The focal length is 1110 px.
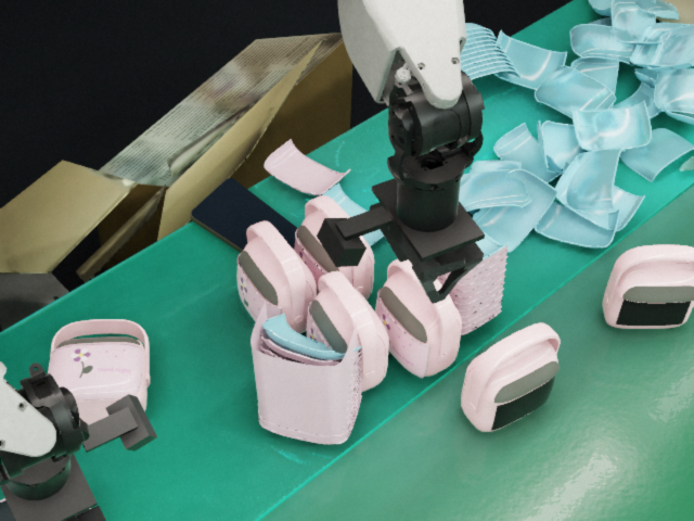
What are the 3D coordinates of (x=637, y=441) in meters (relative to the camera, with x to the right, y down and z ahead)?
(0.326, 0.203, 1.248)

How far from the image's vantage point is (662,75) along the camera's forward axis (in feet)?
5.276

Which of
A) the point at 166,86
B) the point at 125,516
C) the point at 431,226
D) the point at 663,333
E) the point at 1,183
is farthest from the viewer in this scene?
the point at 166,86

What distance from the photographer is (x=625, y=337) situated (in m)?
1.351

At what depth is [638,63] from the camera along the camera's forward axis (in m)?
1.627

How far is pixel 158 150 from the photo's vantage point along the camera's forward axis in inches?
77.96

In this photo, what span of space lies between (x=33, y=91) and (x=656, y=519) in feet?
6.766

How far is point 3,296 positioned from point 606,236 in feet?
3.062

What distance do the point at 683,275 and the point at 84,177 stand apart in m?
0.916

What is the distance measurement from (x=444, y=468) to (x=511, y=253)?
0.339m

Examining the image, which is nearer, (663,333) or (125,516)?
(125,516)

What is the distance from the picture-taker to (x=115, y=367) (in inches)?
47.26

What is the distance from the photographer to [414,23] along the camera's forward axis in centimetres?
92.9

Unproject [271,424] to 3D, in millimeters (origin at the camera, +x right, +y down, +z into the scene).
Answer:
(-82, 179, 1210)

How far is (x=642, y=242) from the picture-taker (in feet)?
4.800

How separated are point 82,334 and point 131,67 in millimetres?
1684

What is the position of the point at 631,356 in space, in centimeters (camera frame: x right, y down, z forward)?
(34.1, 11.5, 133.1)

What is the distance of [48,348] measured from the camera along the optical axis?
4.281 ft

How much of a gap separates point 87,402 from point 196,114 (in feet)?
3.154

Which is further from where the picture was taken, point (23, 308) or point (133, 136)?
point (133, 136)

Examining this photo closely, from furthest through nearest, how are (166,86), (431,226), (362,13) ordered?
(166,86) > (431,226) > (362,13)

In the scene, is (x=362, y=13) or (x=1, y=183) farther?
(x=1, y=183)

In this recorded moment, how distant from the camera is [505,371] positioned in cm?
119.2
